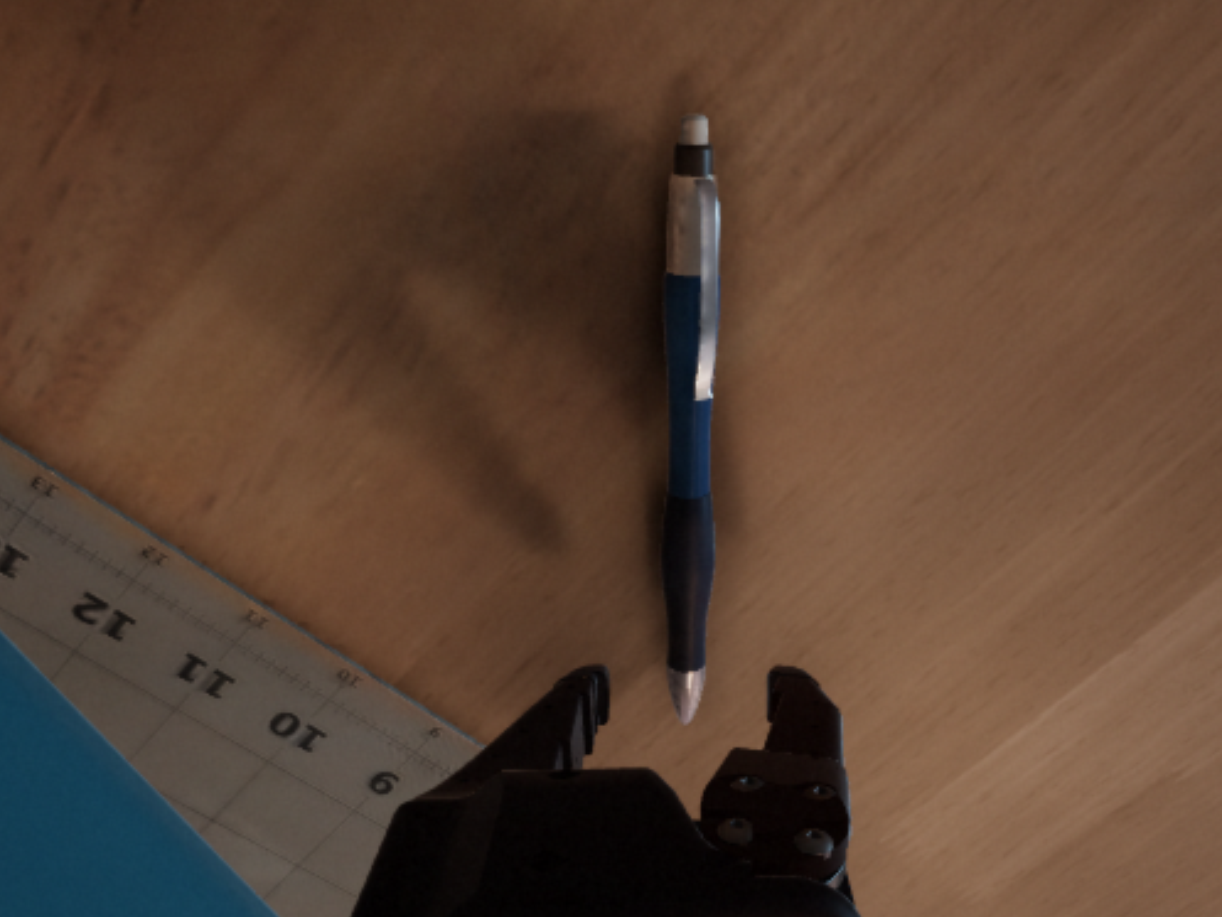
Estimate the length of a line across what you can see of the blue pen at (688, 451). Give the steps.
True size ≈ 13.6 cm
Edges: (684, 725), (695, 115)
Size in pixels = √((695 - 684)² + (725 - 115)²) = 610 px
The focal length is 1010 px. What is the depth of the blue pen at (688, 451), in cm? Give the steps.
Distance = focal length × true size / size in pixels = 1010 × 13.6 / 610 = 22.5 cm
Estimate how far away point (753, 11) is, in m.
0.181
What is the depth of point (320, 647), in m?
0.235
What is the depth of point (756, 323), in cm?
20.8
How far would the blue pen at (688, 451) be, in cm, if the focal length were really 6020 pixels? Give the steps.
Distance = focal length × true size / size in pixels = 6020 × 13.6 / 610 = 134.2 cm
